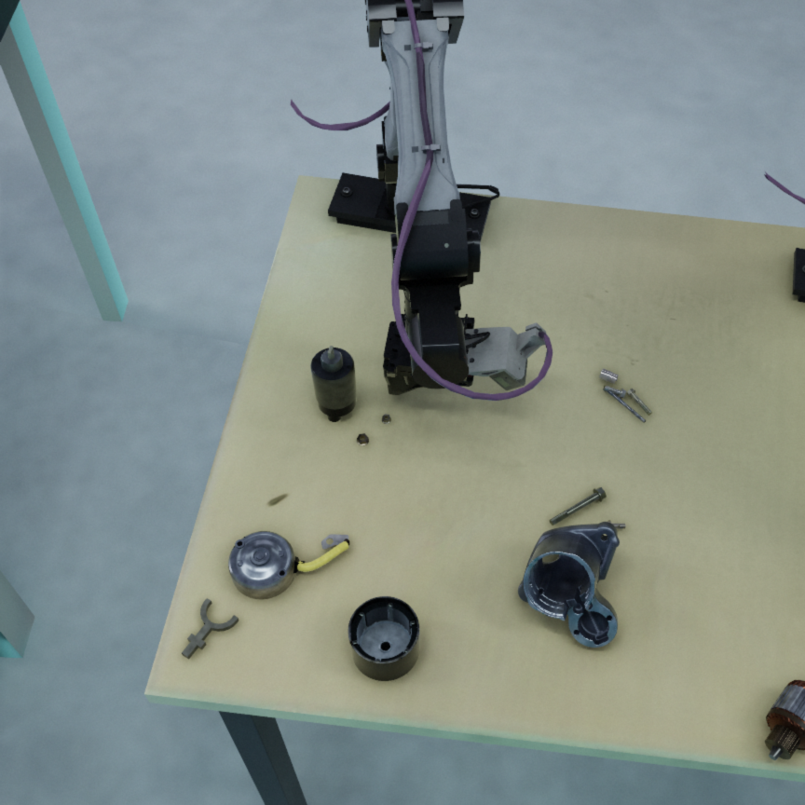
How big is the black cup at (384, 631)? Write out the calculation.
Actual span: about 8.5 cm
Endpoints: (384, 596), (384, 680)
Apparent span = 680 - 596 = 84 px
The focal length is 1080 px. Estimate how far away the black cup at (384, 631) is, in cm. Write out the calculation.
Distance from the camera = focal length * actual span / apparent span = 1080 * 8.5 / 84 = 109.3 cm
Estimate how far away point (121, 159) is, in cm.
258.7
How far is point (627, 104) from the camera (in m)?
2.761
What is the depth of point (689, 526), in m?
1.215
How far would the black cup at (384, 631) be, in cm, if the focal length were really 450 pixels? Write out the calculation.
Distance from the camera = focal length * actual span / apparent span = 450 * 8.5 / 84 = 45.5 cm
